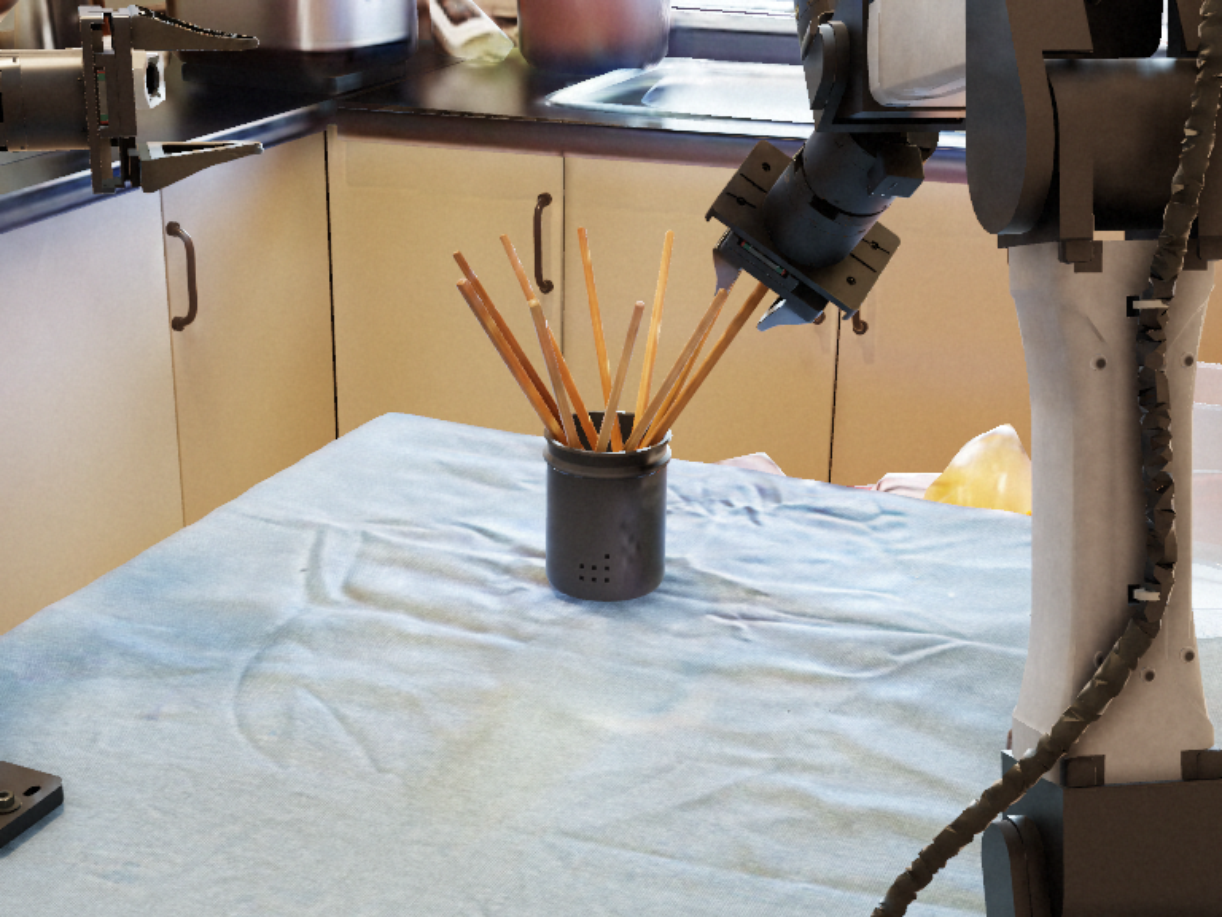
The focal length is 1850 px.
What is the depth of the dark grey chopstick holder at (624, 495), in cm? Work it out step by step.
Physical size ≈ 7.6 cm
Edges: (545, 504), (666, 511)
Apparent size = sqrt((666 - 545)^2 + (511 - 504)^2) = 121 px
Distance = focal length * physical size / apparent size = 1850 * 7.6 / 121 = 116.2 cm
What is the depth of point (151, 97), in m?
1.162
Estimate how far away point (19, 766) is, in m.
0.946
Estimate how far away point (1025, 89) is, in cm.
64.1
